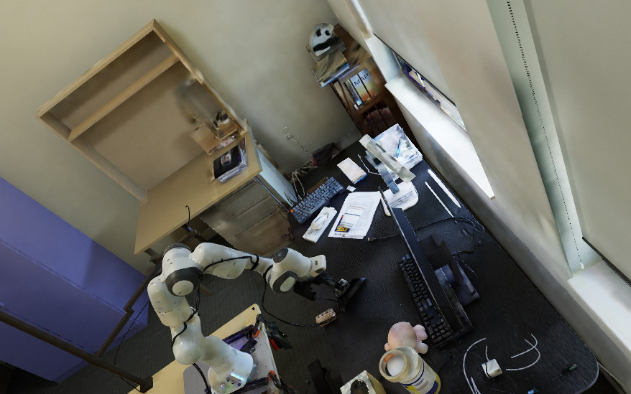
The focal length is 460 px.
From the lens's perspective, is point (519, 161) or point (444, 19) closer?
point (444, 19)

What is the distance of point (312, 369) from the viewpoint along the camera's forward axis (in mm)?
2621

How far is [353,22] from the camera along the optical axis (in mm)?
2706

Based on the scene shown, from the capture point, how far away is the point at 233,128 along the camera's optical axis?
351.9 centimetres

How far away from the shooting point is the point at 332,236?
7.572 ft

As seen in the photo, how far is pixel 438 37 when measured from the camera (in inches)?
51.42

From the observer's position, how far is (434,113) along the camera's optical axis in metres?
2.434

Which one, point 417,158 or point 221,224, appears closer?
point 417,158

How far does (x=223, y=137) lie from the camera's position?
3.524 m

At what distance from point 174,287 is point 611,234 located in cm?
129.6

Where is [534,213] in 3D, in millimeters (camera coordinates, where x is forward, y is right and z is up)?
(1452, 709, -54)

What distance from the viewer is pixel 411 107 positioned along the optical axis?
2578mm

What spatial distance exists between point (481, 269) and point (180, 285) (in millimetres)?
1111

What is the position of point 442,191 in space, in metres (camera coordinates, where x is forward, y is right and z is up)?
(2.107, 0.591, 0.023)

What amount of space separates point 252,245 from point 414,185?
1.656 metres

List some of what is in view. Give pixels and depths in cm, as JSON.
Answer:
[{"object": "black computer monitor", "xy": [431, 258], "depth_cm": 159.4}, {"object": "desk lamp", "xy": [385, 158], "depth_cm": 188.1}]

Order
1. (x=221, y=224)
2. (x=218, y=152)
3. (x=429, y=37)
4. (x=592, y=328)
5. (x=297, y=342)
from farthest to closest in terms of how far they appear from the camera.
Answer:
(x=218, y=152) > (x=221, y=224) > (x=297, y=342) > (x=592, y=328) > (x=429, y=37)

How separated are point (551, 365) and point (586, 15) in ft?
3.621
